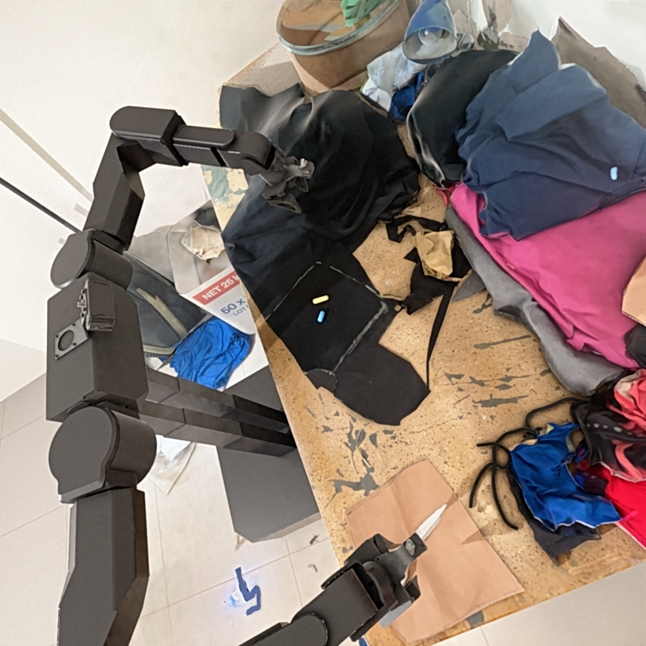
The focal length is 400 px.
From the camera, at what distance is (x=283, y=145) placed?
1143mm

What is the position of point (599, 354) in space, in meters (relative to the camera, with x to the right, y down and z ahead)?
(0.473, 0.054, 0.677)

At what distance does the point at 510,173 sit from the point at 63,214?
1910mm

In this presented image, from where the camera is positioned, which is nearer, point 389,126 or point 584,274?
point 584,274

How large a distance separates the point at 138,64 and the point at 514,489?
5.863ft

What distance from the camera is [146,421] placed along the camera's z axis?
89.9 centimetres

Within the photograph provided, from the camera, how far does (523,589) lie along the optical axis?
64.5 centimetres

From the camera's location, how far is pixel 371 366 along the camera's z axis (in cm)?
88.8

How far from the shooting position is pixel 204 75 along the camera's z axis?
1.574 metres

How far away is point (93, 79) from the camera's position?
4.782 feet

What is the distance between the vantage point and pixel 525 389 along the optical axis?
75.5 centimetres

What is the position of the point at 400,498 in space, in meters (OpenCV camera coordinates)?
(0.151, 0.342, 0.771)

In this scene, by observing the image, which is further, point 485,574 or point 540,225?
point 540,225

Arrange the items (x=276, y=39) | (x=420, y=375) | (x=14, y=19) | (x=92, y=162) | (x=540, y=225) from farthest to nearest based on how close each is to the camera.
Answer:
(x=92, y=162)
(x=276, y=39)
(x=14, y=19)
(x=420, y=375)
(x=540, y=225)

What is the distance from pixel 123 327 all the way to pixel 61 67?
1.235 m

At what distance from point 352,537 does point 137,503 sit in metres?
0.412

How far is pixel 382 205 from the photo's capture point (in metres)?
1.022
